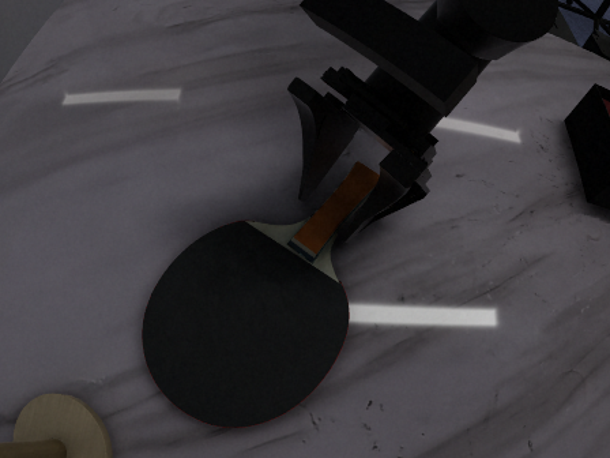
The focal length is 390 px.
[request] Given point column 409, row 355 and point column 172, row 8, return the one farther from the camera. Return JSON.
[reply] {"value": "point column 172, row 8"}
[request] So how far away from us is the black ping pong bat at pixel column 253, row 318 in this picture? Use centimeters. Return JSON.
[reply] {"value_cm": 28.4}
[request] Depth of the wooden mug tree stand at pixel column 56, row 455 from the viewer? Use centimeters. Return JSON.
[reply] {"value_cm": 20.8}
